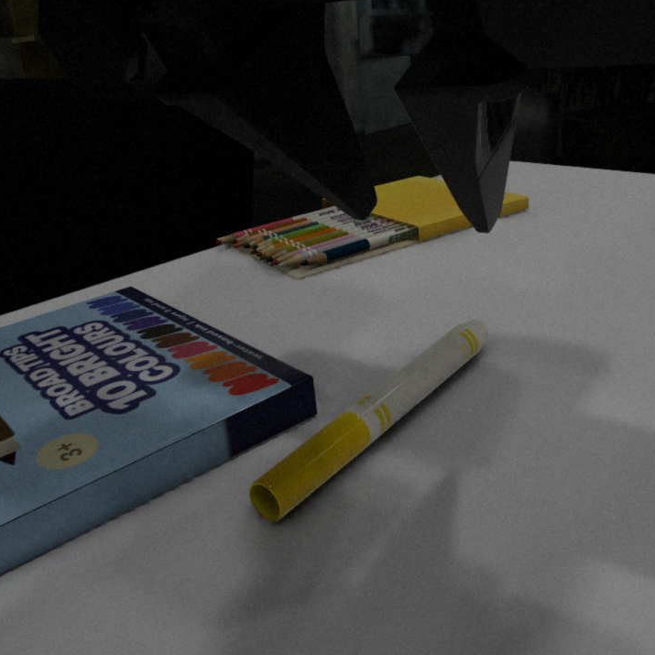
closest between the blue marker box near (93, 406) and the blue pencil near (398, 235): blue marker box
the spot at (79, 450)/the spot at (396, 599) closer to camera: spot at (396, 599)
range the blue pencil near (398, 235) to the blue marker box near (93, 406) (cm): 25
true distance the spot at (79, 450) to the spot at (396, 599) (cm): 12
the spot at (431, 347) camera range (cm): 29
